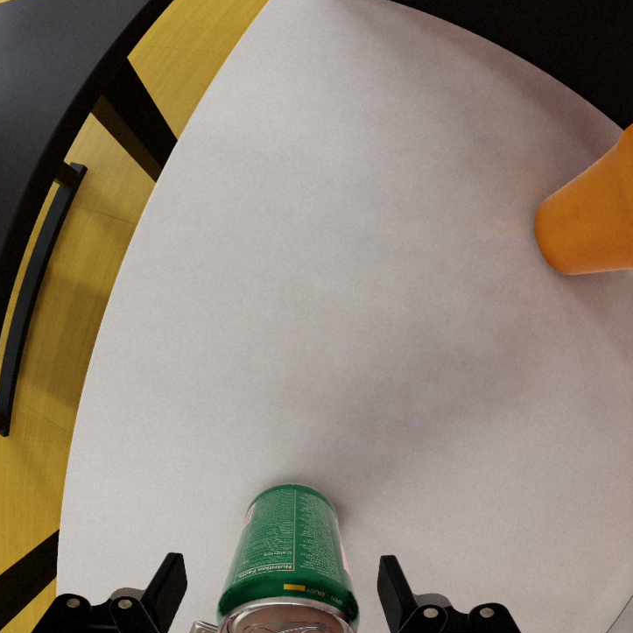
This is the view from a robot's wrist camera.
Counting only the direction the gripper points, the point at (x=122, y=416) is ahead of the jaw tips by 5.4 centimeters.
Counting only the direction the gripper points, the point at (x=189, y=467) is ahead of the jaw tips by 5.4 centimeters.
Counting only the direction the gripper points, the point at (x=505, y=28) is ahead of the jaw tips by 3.3 centimeters.
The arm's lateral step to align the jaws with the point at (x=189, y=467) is 5.8 centimeters to the left.
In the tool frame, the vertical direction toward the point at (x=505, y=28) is up.
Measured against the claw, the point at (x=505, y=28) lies right.
